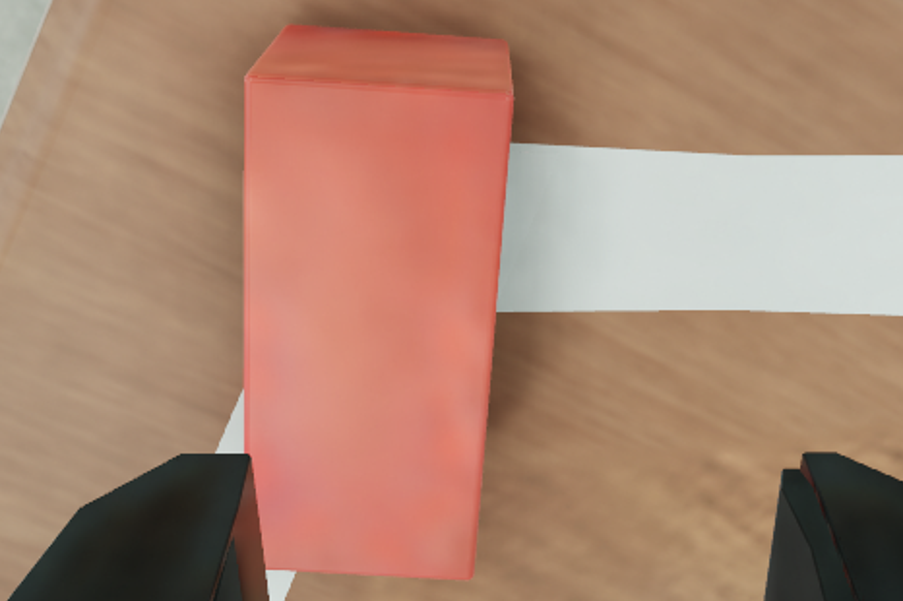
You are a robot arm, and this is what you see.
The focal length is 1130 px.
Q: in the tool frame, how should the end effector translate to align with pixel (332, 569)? Left 21 mm; down 34 mm.
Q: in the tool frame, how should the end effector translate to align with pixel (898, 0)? Right 49 mm; up 26 mm.
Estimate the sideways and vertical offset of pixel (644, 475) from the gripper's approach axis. Right 20 mm; down 42 mm.
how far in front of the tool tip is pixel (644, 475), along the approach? Around 59 mm.
